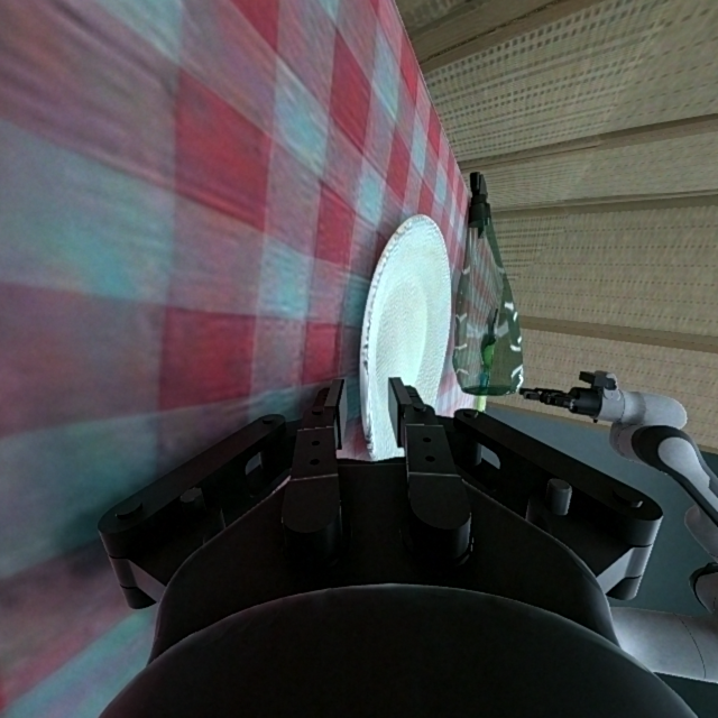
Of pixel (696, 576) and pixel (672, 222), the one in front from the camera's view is pixel (696, 576).
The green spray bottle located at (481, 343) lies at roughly 0.368 m from the camera.
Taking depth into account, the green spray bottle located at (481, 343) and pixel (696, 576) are 0.947 m apart.
